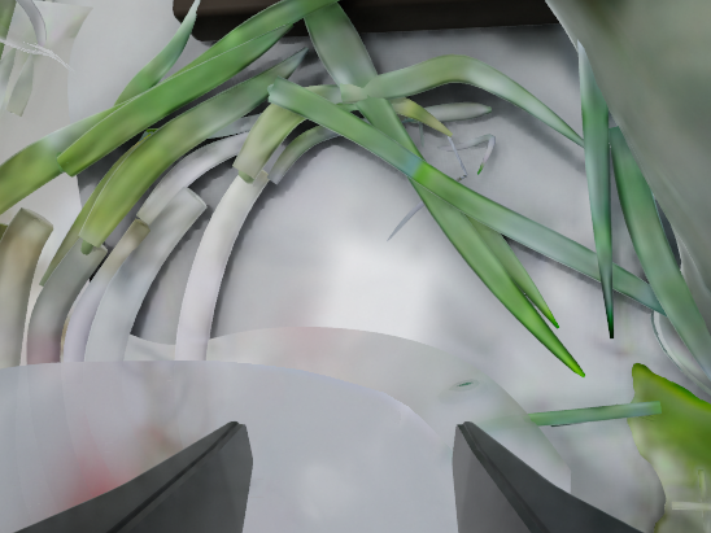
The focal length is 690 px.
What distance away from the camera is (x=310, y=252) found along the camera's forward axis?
0.264 m

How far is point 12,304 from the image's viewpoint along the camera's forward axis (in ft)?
0.900

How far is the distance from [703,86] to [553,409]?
126 mm

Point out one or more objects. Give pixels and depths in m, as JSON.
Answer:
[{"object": "long green onion", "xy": [240, 204], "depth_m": 0.261}]

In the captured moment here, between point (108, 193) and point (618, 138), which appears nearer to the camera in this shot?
point (618, 138)

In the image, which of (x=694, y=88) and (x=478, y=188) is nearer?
(x=694, y=88)

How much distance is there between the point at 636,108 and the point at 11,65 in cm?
25.0

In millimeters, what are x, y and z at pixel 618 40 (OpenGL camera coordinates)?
(67, 57, -173)

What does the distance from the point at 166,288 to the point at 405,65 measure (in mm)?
127

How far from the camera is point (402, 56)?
0.267m

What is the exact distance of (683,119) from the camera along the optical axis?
160 mm

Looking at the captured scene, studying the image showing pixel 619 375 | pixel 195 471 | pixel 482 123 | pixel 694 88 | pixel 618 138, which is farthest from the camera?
pixel 482 123

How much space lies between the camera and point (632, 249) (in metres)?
0.239

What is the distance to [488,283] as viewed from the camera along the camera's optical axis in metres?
0.244

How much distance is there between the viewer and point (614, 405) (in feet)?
0.747

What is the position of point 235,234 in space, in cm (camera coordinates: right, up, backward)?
(-4.6, 1.2, -26.4)

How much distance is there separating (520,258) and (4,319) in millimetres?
199

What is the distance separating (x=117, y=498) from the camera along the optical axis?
0.243 ft
